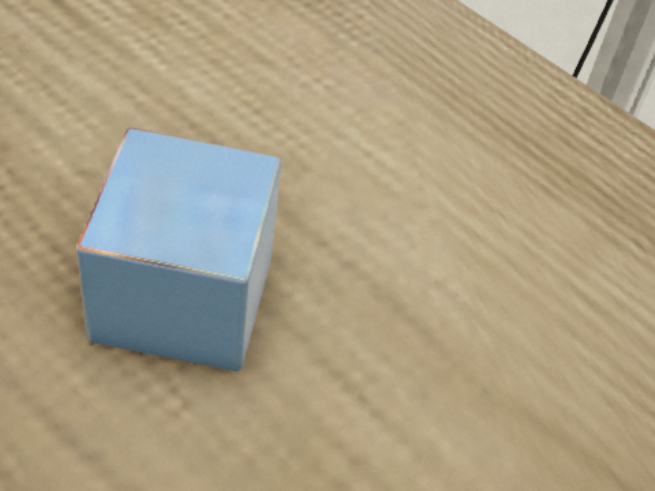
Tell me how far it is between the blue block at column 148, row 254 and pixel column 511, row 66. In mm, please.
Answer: ~116 mm
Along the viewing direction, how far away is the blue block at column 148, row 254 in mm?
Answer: Its depth is about 202 mm.
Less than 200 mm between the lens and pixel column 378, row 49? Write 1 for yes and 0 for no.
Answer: 0
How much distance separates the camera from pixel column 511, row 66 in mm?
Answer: Maybe 281 mm.
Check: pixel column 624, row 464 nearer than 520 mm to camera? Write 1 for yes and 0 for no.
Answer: 1
